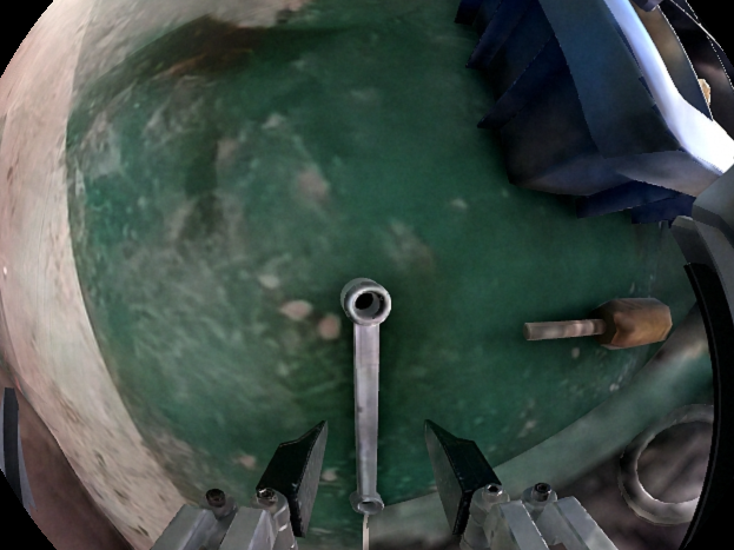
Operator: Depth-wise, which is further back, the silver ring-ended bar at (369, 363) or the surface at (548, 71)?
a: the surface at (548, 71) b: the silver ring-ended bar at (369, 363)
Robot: b: the silver ring-ended bar at (369, 363)
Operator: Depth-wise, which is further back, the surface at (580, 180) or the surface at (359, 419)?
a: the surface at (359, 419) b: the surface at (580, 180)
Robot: a: the surface at (359, 419)
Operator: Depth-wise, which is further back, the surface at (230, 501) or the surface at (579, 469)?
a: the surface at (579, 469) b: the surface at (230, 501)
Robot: a: the surface at (579, 469)
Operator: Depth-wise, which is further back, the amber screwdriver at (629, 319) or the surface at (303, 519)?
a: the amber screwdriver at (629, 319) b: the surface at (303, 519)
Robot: a: the amber screwdriver at (629, 319)
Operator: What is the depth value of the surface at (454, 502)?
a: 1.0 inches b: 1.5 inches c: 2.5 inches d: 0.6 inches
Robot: c: 2.5 inches
